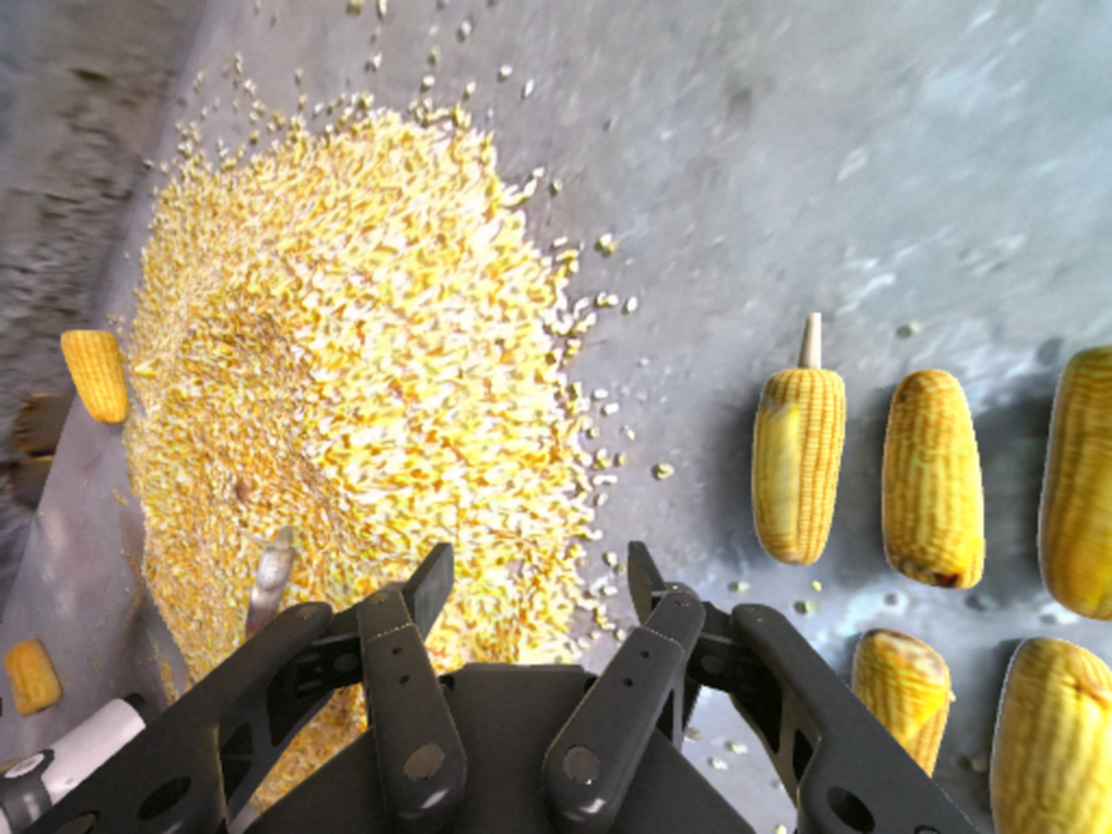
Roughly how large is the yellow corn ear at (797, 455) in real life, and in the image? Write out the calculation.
Physical span ≈ 19.5 cm
Opposite edges: (792, 566), (804, 328)
Apparent span = √((804 − 792)² + (566 − 328)²) = 238 px
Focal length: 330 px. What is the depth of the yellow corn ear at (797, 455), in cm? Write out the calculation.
Depth = focal length × physical span ÷ apparent span = 330 × 19.5 ÷ 238 = 27.0 cm
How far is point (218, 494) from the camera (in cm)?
45.2
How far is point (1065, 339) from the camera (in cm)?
25.1
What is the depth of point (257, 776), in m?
0.08
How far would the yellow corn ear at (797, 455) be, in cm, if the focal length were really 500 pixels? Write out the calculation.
Depth = focal length × physical span ÷ apparent span = 500 × 19.5 ÷ 238 = 41.0 cm
